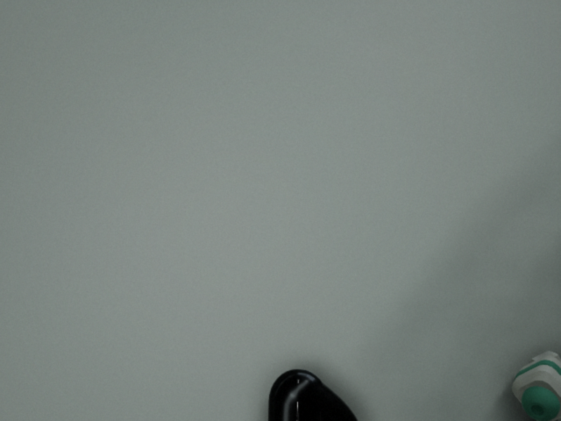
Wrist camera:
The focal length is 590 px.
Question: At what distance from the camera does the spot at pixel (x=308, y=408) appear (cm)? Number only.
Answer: 16.3

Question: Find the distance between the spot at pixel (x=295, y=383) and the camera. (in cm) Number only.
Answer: 16.4

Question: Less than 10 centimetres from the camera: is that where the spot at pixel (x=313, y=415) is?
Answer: No.

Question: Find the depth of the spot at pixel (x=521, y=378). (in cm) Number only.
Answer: 15.7

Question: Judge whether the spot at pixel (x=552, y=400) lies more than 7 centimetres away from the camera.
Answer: Yes.

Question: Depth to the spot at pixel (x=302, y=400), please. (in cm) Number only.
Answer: 16.3

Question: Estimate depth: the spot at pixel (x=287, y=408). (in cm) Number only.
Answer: 16.3

